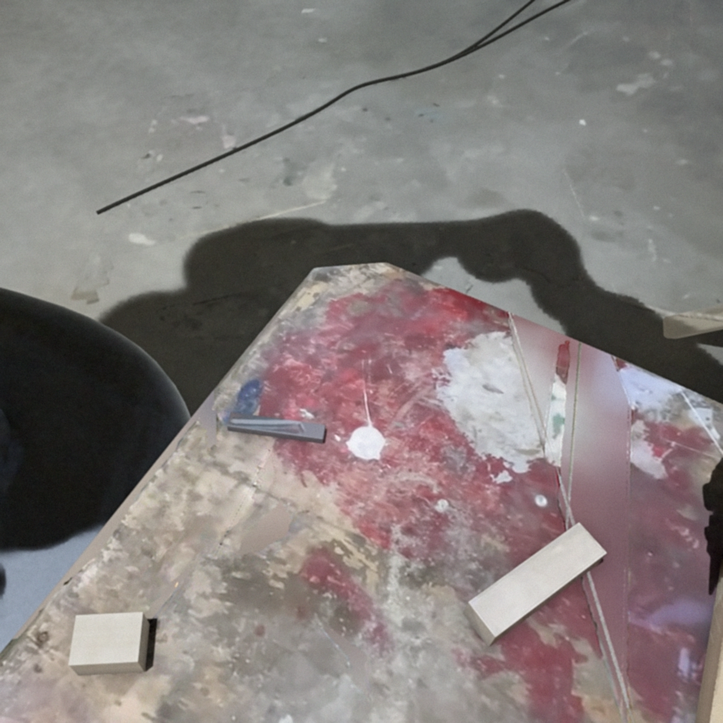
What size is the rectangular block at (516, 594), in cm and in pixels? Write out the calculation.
True span ≈ 8.6 cm
Edge pixels: (473, 628), (593, 537)
Span in the image = √((593 - 473)² + (628 - 537)²) = 151 px
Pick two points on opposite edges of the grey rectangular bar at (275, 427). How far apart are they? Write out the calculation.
True span ≈ 6.2 cm
Edge pixels: (228, 421), (324, 434)
Span in the image = √((324 - 228)² + (434 - 421)²) = 97 px
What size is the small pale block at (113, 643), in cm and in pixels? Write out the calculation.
True span ≈ 3.7 cm
Edge pixels: (71, 645), (147, 642)
Span in the image = √((147 - 71)² + (645 - 642)²) = 76 px
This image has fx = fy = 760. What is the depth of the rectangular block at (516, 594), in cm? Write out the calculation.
Depth = focal length × true span / span in the image = 760 × 8.6 / 151 = 43.3 cm
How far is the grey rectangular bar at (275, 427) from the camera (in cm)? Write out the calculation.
Depth = focal length × true span / span in the image = 760 × 6.2 / 97 = 48.6 cm
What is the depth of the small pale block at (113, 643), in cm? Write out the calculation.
Depth = focal length × true span / span in the image = 760 × 3.7 / 76 = 37.0 cm
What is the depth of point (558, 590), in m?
0.416
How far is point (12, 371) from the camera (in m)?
0.725
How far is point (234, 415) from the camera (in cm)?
48.3
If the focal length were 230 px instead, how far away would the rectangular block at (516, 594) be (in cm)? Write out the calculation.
Depth = focal length × true span / span in the image = 230 × 8.6 / 151 = 13.1 cm
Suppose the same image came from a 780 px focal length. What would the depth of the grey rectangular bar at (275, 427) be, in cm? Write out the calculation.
Depth = focal length × true span / span in the image = 780 × 6.2 / 97 = 49.9 cm
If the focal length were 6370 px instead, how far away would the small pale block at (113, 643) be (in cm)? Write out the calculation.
Depth = focal length × true span / span in the image = 6370 × 3.7 / 76 = 310.1 cm
